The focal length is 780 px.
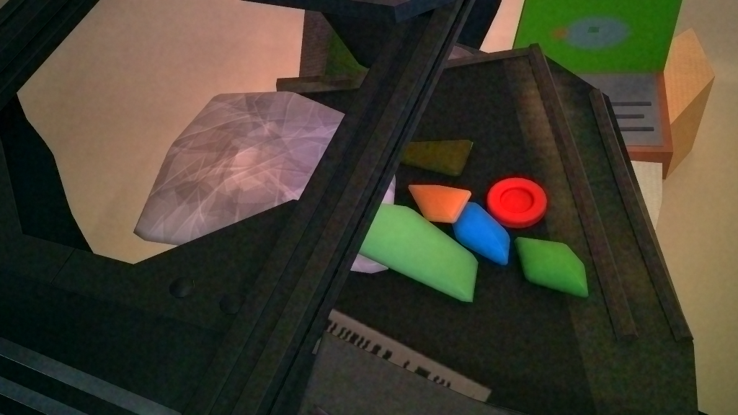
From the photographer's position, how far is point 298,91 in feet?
1.633

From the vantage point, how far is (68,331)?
9.99 inches

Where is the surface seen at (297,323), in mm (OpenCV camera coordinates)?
(-21, 33, 223)

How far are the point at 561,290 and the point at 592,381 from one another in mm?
46

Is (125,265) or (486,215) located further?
(486,215)

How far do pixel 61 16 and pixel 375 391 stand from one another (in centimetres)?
23.5

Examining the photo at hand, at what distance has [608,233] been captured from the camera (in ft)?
1.330

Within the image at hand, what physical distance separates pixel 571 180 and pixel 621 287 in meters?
0.074

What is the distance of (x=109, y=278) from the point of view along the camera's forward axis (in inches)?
10.29

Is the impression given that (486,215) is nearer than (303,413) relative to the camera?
No

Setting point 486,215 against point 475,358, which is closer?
point 475,358

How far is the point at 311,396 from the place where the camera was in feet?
0.750

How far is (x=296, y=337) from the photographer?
0.223m

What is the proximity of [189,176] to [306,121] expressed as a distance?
7.4 cm

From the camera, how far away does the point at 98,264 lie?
0.266 m

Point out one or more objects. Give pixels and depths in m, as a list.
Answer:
- red disc [530,204]: 0.418 m

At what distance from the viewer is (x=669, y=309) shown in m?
0.368

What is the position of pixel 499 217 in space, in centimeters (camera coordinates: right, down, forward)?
(6.9, 0.5, 41.1)
